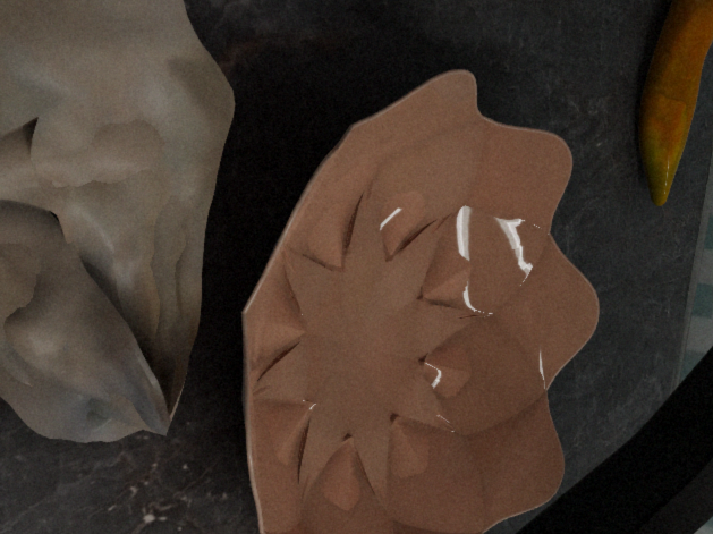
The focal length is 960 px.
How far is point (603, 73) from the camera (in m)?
0.630
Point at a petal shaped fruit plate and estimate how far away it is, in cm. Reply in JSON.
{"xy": [391, 353], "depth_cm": 49.4}
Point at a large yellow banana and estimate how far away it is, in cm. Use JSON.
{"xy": [675, 82], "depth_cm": 65.5}
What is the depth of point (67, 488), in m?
0.366
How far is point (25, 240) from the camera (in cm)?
32.0
